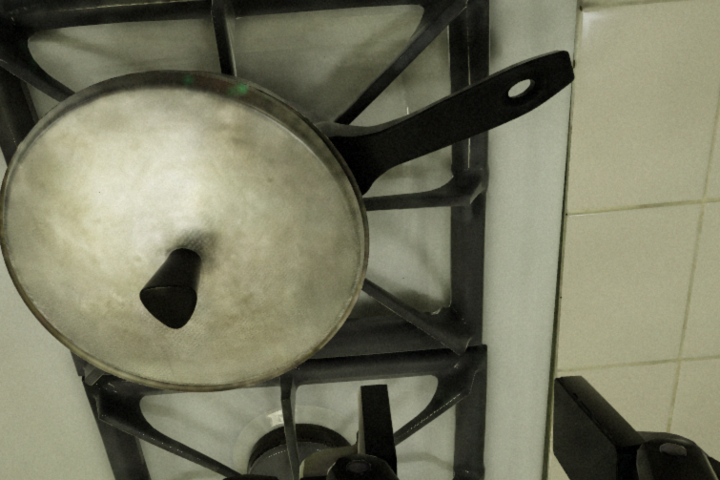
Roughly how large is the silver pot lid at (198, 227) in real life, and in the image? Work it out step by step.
True size ≈ 15.1 cm
Edge pixels: (2, 227), (363, 227)
Size in the image = 363 − 2 = 361 px
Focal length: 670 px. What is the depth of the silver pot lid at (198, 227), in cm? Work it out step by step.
Depth = focal length × true size ÷ size in the image = 670 × 15.1 ÷ 361 = 28.0 cm
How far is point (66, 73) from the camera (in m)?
0.367
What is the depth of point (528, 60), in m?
0.285
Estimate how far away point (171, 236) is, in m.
0.282
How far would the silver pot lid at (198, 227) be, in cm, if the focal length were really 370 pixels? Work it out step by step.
Depth = focal length × true size ÷ size in the image = 370 × 15.1 ÷ 361 = 15.5 cm
